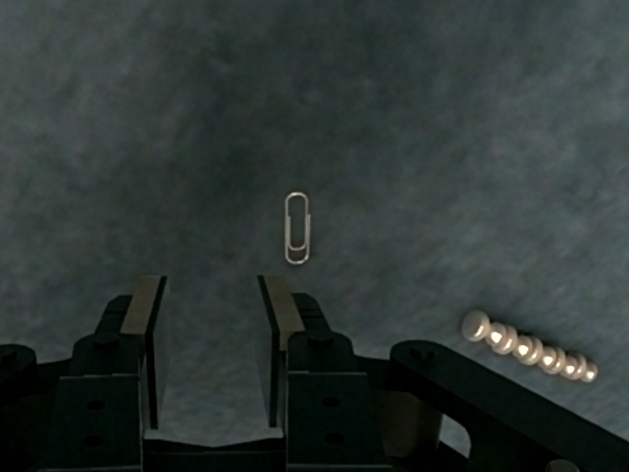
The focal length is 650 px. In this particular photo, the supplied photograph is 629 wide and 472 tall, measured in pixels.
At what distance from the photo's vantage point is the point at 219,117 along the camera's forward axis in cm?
17.3

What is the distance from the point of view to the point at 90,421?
0.259ft

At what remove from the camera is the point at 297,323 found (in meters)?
0.129

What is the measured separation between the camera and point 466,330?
0.767 ft

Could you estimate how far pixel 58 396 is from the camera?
84mm

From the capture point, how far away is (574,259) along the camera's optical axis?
22.8 cm

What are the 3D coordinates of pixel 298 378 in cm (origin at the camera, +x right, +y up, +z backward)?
(-0.2, -2.1, -9.4)

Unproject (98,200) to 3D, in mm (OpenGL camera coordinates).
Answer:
(-63, 11, -184)

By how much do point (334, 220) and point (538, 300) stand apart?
9.3 centimetres

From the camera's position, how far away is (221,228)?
197 millimetres

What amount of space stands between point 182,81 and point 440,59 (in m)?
0.070

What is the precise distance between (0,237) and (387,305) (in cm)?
13.3

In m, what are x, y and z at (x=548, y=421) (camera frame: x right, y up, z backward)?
(0.037, -0.028, -0.093)

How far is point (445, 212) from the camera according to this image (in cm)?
20.5

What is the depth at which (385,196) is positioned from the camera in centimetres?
19.8

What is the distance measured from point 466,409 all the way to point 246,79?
0.344 ft
